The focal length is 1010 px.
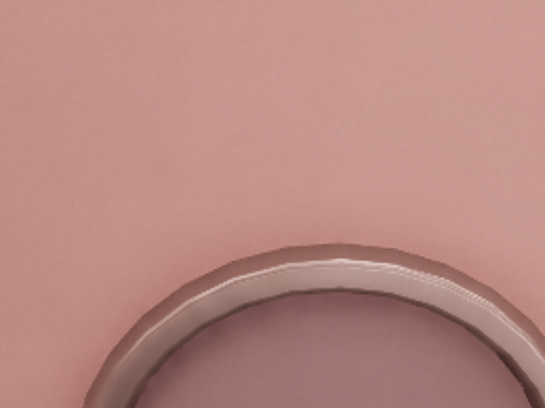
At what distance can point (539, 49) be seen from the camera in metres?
0.043

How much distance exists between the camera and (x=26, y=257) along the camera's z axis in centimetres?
4.7

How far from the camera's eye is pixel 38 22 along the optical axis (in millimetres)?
43

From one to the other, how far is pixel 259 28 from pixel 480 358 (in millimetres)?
19

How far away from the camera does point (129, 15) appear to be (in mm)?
43

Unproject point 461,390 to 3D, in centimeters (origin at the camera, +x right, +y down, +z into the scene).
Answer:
(0.9, 0.9, 4.8)

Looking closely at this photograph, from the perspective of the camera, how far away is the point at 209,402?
49mm

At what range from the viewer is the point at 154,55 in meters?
0.044

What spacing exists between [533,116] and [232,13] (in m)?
0.014

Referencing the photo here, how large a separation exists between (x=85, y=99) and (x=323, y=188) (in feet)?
0.037

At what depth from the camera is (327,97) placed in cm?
4.4

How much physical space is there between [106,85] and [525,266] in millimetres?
21

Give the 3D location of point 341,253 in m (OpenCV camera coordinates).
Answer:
(0.003, 0.002, 0.046)

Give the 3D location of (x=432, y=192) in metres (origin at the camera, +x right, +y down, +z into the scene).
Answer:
(0.007, -0.001, 0.045)

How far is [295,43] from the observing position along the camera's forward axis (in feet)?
0.142

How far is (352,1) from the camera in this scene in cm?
4.3
